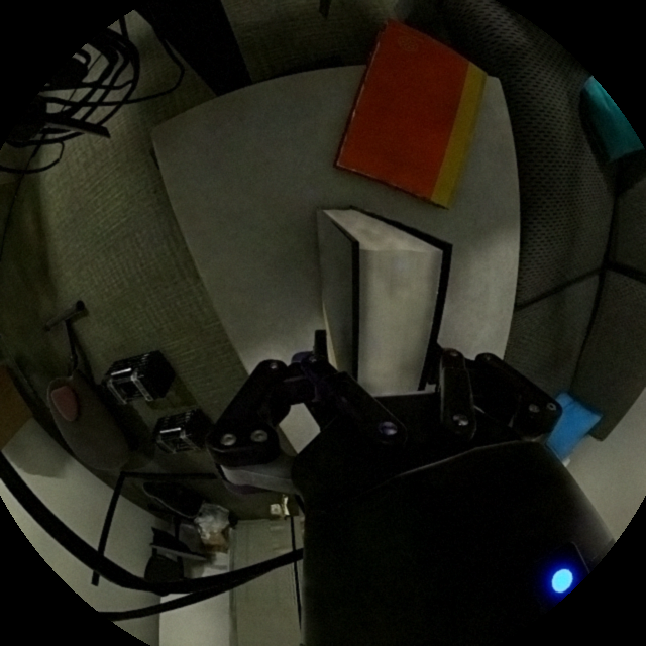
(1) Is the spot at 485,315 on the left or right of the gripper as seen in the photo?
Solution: right
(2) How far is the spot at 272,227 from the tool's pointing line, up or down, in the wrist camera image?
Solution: up 7.7 cm
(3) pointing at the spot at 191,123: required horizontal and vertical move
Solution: left 20.3 cm, up 23.3 cm
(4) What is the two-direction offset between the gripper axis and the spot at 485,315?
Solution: right 29.0 cm, down 6.9 cm
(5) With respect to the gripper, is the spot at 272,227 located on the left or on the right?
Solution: left
